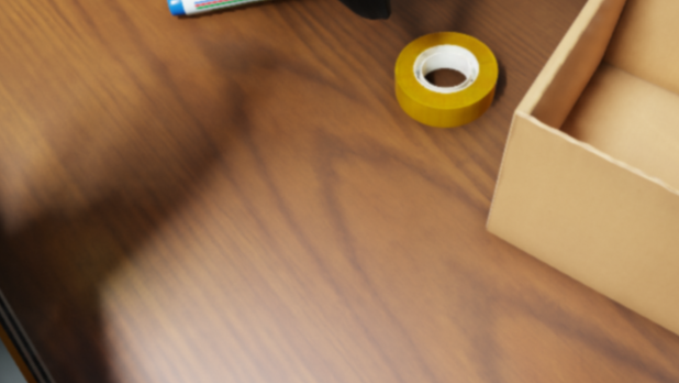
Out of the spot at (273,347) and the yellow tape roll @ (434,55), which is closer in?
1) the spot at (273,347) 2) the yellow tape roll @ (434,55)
1
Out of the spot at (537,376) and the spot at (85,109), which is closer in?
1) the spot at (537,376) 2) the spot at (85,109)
1
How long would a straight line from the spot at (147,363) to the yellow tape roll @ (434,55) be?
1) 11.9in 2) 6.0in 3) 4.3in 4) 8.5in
4
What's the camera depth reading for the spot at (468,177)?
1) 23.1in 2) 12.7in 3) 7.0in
2
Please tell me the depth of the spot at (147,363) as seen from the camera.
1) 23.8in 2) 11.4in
2
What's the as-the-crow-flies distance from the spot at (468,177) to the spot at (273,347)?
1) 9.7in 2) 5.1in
2
